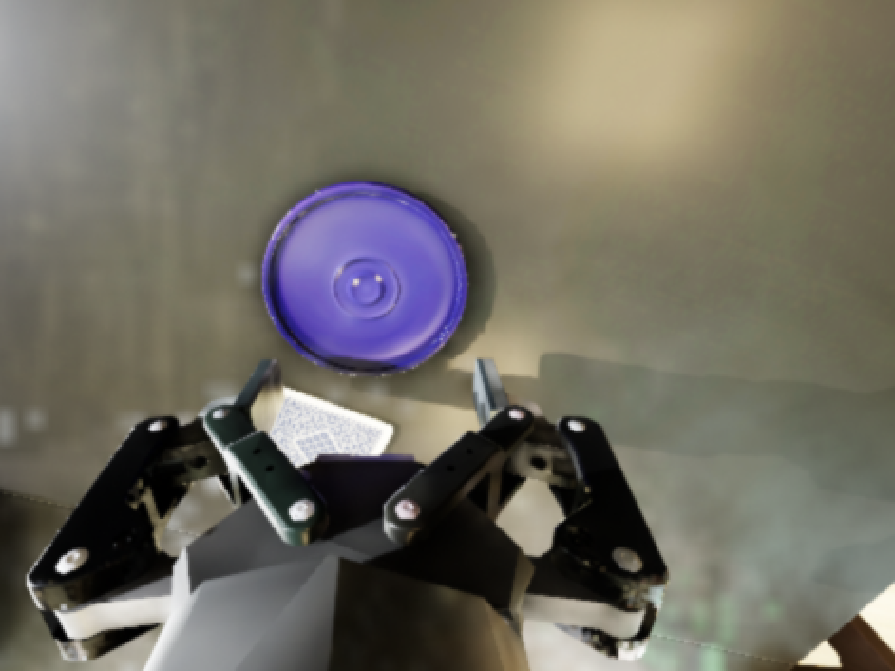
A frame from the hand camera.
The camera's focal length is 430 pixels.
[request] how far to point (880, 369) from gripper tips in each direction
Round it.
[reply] For the jaws to reach point (880, 369), they need to travel 10 inches right, 0 inches down and 0 inches forward.
